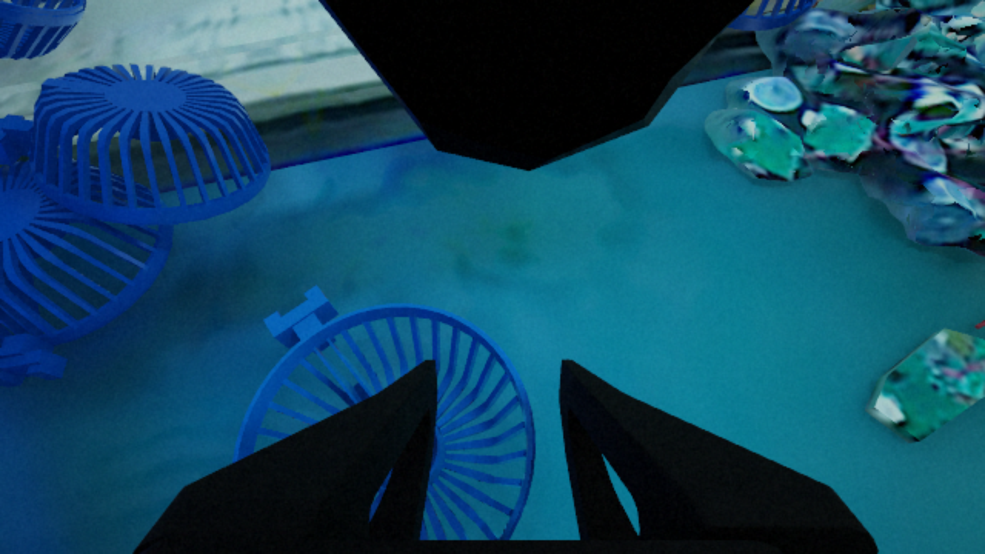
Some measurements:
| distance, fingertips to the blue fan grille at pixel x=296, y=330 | 6.9 cm |
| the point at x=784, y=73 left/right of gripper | right |
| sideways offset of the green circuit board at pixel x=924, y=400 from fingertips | 14.7 cm right |
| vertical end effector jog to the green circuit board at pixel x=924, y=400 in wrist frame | 2.2 cm down |
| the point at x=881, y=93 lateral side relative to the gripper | right |
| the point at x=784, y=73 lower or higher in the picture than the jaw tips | higher |
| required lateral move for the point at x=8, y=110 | left |
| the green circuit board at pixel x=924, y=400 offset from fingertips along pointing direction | 1.8 cm |
